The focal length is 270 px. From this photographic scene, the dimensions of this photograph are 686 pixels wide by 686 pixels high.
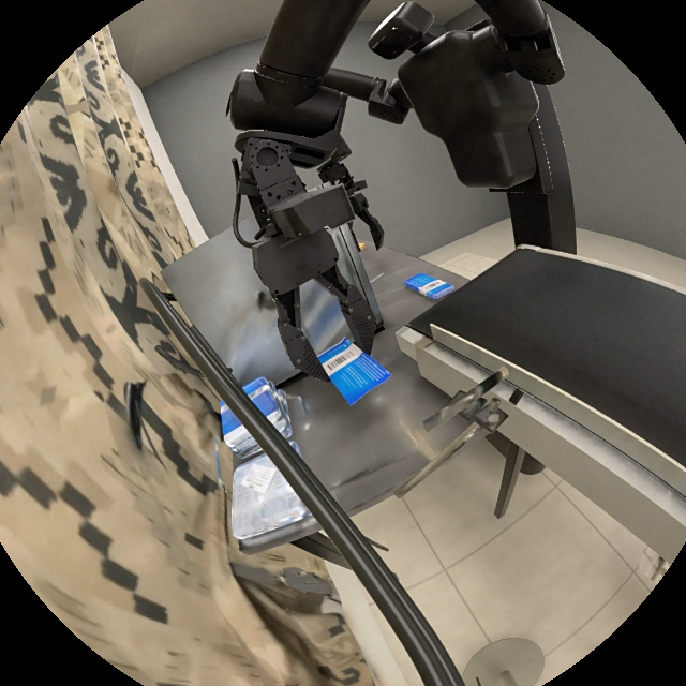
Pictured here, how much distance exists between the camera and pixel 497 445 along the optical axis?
2.534 feet

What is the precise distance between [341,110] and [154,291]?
0.873ft

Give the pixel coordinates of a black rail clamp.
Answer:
(492, 415)

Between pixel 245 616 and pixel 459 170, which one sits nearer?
pixel 245 616

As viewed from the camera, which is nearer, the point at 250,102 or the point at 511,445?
the point at 250,102

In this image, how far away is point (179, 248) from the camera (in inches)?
29.63

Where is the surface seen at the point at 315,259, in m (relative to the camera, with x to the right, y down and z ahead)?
(-0.027, -0.082, 0.260)

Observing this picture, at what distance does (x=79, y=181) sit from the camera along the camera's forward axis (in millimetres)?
252

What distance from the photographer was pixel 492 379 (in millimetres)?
203

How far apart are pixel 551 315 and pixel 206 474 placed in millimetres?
525

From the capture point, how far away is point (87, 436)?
0.179 m

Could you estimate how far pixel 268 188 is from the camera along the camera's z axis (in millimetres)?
210

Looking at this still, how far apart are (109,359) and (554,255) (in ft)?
2.260

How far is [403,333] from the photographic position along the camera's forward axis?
344 mm

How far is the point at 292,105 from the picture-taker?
0.651ft

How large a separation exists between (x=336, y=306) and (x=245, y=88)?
0.360m

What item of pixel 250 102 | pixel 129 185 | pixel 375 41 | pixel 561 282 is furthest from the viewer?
pixel 129 185

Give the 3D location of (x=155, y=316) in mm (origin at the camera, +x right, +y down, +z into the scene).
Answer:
(-361, -51, 441)
